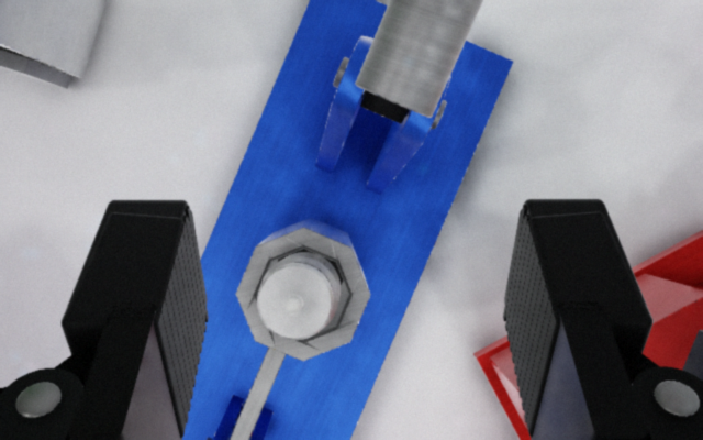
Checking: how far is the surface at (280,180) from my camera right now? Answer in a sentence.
I'd estimate 11 in.
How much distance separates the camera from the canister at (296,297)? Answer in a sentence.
It's about 7 in away.
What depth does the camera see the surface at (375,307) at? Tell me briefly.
About 11 in.
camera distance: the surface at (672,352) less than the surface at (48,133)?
yes
